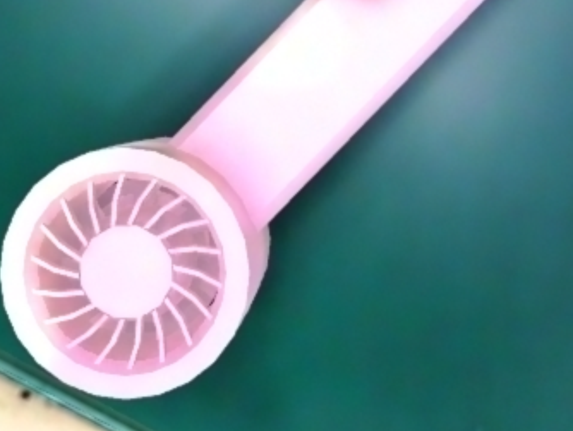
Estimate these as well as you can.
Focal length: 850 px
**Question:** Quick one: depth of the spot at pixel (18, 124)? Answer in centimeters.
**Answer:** about 25.5 centimeters

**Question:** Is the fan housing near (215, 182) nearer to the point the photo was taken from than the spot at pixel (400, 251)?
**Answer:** yes

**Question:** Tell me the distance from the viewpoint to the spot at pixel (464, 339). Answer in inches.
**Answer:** about 10.0 inches

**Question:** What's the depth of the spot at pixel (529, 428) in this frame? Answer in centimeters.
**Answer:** about 25.6 centimeters

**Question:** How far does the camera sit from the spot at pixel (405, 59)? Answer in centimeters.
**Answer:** about 21.4 centimeters

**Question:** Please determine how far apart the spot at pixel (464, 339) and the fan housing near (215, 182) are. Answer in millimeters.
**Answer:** about 93 millimeters

